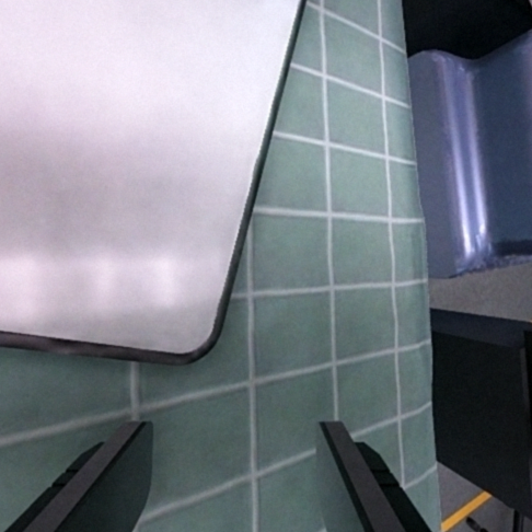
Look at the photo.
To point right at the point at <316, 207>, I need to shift 3.8 centimeters to the right and 8.6 centimeters up.
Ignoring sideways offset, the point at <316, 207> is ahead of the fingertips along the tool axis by 6.0 centimeters.
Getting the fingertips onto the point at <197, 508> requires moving 1.7 centimeters to the left, 4.0 centimeters down and 3.6 centimeters forward.
